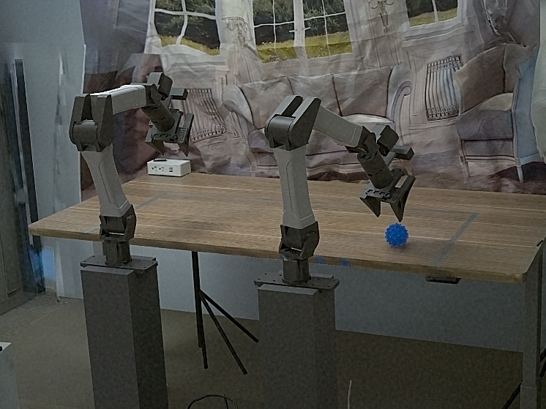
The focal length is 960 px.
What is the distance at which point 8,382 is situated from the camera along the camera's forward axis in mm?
3501

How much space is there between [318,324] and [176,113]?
0.783m

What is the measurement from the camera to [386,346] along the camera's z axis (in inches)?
158.52

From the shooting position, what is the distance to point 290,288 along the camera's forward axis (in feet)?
7.436

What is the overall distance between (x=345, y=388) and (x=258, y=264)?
32.84 inches

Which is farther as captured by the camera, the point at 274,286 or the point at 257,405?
the point at 257,405

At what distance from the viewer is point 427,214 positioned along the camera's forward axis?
2.819 metres

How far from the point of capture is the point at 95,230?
2.835m

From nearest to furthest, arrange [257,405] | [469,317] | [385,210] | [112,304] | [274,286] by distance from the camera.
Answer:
[274,286] → [112,304] → [385,210] → [257,405] → [469,317]

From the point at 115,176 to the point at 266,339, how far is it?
0.559 m

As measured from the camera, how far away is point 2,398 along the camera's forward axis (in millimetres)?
3467

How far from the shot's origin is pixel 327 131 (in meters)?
2.266

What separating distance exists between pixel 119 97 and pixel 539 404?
1.511 meters

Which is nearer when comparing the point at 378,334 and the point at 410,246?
the point at 410,246

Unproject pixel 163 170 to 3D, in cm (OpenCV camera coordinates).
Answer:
(-39.0, -12.3, 343.8)

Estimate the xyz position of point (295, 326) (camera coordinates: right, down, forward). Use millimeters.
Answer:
(53, 288, 2261)

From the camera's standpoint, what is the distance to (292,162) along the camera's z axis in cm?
219.5

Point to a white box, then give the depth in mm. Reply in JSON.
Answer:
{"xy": [178, 170], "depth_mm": 3412}
